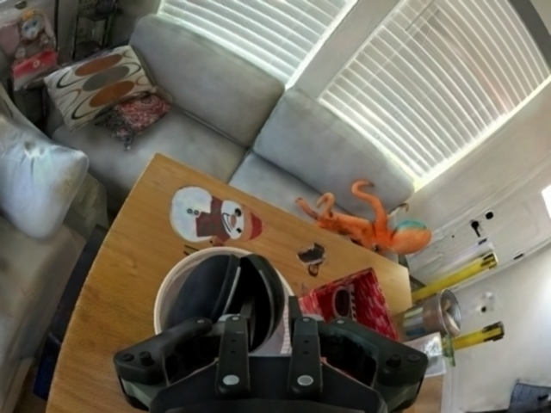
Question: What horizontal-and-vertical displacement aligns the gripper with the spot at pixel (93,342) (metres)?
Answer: Approximately 0.198 m to the left and 0.075 m down.

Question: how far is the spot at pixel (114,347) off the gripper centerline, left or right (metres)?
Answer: 0.175 m to the left, more or less.

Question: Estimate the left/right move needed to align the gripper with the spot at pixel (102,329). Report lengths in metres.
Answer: From here, 0.190 m to the left.

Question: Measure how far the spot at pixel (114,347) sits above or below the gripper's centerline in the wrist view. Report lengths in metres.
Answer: Roughly 0.082 m down.

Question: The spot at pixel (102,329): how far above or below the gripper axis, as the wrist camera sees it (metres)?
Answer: Shift 0.064 m down to line up.

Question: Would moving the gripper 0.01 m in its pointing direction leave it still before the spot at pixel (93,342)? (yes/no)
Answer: Yes

